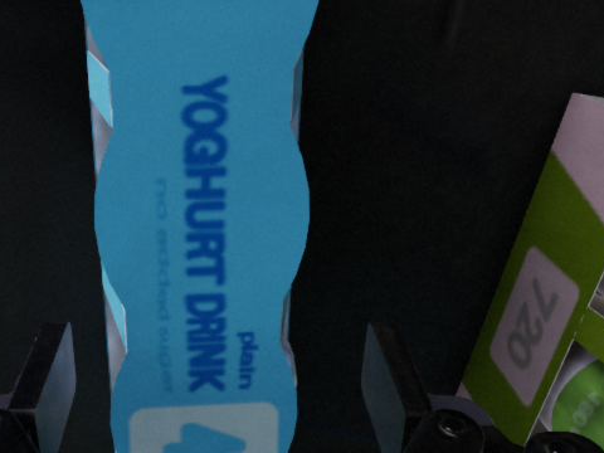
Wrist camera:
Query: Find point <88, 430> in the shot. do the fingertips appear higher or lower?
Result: higher
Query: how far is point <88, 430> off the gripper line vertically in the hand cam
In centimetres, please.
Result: down by 12.2
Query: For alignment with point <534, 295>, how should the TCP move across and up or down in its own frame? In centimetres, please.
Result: right by 12.9 and down by 2.9
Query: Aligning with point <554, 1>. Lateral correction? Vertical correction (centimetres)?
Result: right by 12.7 and up by 8.1
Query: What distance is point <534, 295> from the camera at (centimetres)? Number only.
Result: 25.7
